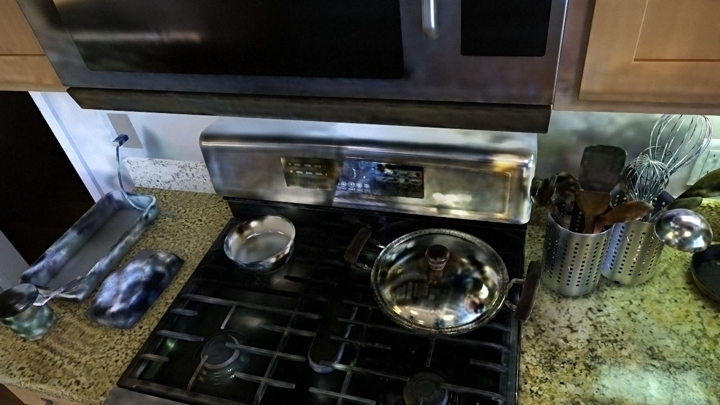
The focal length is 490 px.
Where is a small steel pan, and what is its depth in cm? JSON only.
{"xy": [264, 245], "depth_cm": 120.9}
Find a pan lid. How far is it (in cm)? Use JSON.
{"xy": [437, 271], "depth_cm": 95.1}
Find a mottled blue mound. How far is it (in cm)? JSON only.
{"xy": [122, 294], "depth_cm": 114.3}
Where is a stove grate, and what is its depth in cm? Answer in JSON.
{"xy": [169, 319], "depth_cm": 108.6}
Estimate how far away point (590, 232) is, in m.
0.966
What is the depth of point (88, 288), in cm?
118.8
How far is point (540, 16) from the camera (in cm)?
53.3
